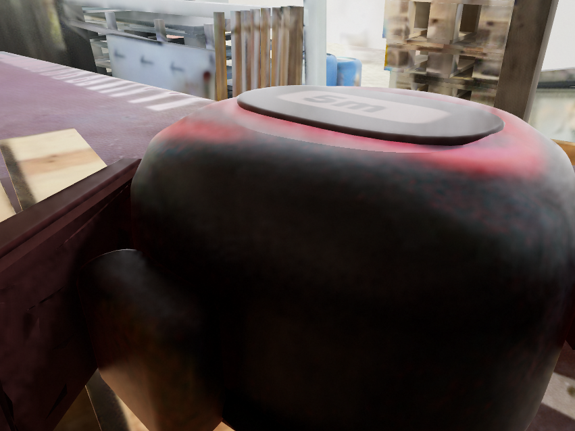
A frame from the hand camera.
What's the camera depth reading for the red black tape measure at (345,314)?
~4.1 cm
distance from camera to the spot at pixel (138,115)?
~97.3 cm
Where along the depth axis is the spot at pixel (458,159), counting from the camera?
~4.7 cm
